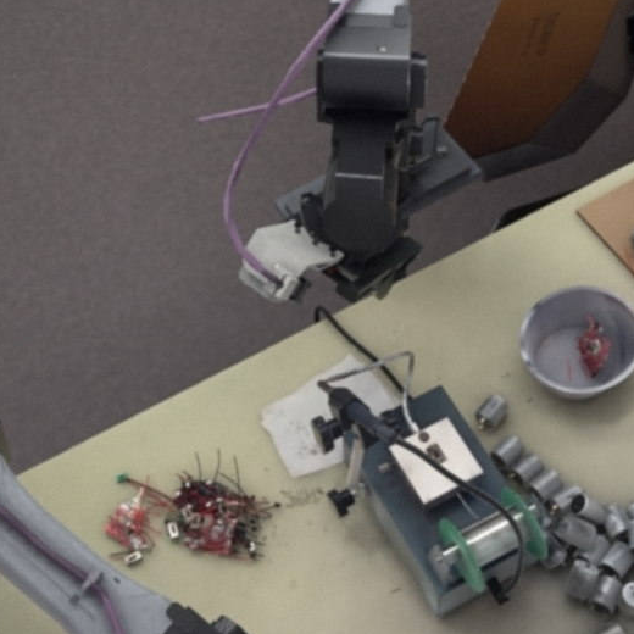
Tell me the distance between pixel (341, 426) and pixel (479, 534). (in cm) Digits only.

15.1

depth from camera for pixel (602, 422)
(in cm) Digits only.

120.8

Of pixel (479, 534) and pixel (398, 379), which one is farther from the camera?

pixel (398, 379)

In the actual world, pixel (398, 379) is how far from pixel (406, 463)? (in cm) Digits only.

17.0

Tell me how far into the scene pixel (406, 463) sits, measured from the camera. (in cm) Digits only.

108.9

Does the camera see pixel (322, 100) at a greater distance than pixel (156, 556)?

No.

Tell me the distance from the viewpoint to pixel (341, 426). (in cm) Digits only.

100.8

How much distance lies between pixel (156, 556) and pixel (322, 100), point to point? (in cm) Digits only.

48.5

